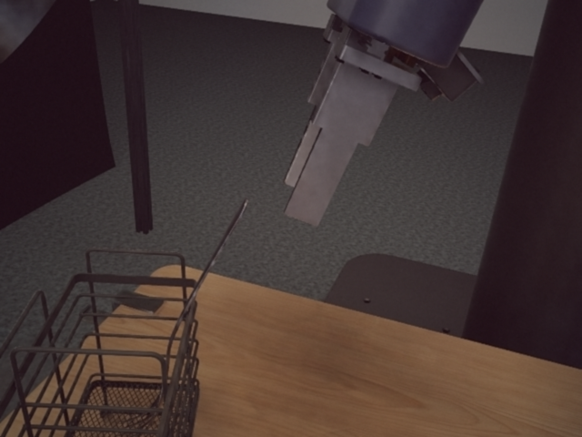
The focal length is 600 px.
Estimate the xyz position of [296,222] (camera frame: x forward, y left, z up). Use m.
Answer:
(1.982, -0.017, -0.014)

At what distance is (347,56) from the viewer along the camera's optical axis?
254 millimetres

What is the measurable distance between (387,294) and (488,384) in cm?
46.6

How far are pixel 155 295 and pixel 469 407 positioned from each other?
11.92 inches

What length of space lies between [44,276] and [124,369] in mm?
1269

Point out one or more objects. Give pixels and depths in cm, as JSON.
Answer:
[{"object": "black wire utensil basket", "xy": [176, 387], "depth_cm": 32.7}]

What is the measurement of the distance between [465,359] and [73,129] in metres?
1.812

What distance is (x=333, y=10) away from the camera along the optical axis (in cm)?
30.5

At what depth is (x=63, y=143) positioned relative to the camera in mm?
2020

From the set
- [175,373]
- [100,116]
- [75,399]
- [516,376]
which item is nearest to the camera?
[175,373]

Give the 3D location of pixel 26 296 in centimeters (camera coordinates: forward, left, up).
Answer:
(156.1, 68.7, -20.2)

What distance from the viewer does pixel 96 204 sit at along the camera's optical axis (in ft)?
6.601

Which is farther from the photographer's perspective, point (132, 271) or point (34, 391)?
point (132, 271)

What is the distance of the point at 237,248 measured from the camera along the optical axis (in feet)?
5.986

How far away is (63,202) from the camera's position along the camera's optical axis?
6.593 feet

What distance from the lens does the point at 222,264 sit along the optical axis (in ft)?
5.716

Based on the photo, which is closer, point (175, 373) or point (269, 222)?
point (175, 373)

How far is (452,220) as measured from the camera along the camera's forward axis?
2056mm
